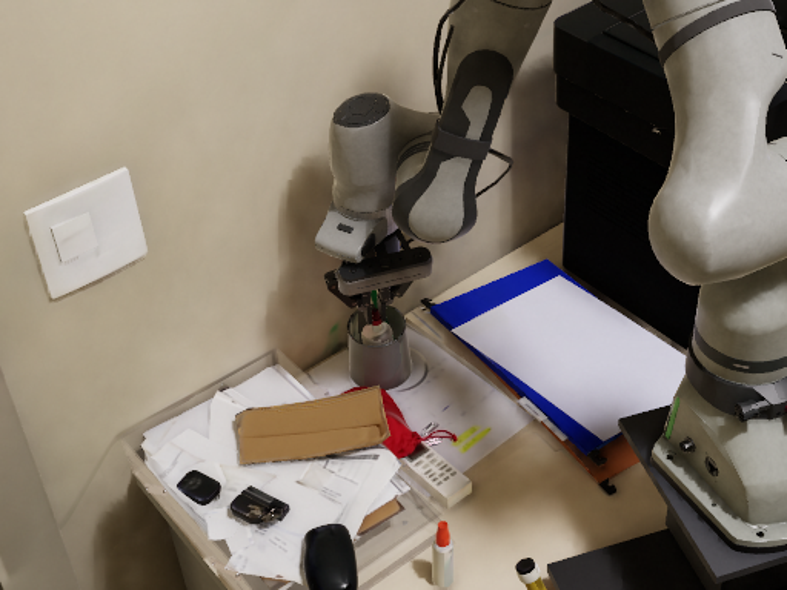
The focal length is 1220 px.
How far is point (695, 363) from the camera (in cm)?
129.0
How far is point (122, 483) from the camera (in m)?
1.70
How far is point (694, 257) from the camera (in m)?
1.11
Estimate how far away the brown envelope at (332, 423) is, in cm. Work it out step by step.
True size ≈ 19.6 cm
Opposite edges: (240, 439), (385, 414)
Size in pixels = √((385 - 240)² + (439 - 414)²) = 147 px
Distance = focal length · true size / size in pixels = 1220 · 19.6 / 147 = 162.7 cm
